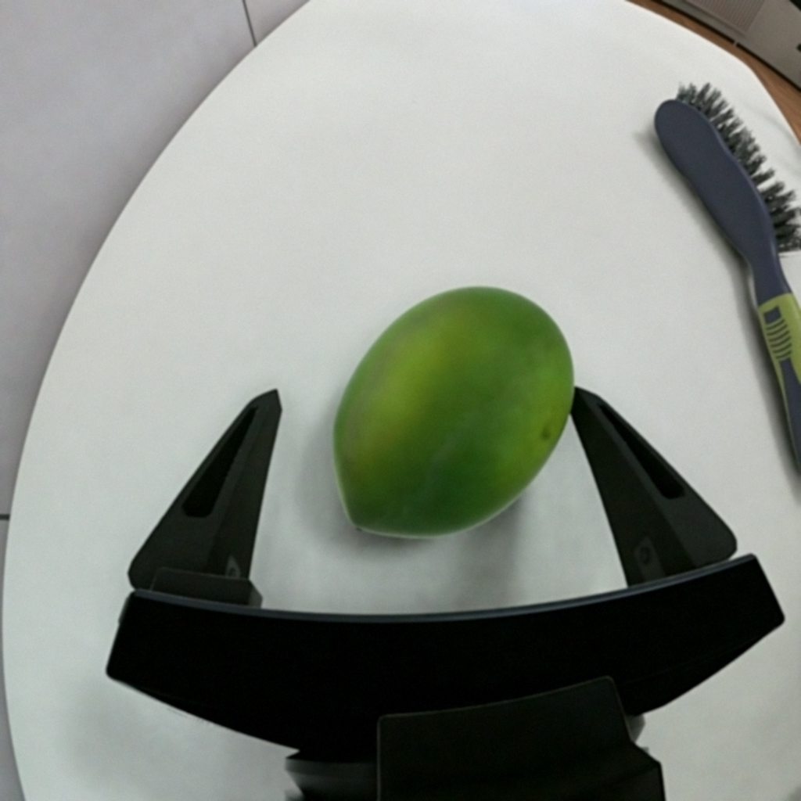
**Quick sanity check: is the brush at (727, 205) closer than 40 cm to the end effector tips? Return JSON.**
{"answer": true}

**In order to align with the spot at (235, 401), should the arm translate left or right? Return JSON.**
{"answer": "left"}

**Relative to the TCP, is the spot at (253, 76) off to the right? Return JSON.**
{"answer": false}

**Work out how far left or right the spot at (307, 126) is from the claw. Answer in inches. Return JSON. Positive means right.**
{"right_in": -2.4}

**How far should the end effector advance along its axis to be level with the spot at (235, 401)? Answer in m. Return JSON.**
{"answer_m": 0.026}

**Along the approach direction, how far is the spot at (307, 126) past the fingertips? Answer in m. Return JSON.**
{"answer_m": 0.158}

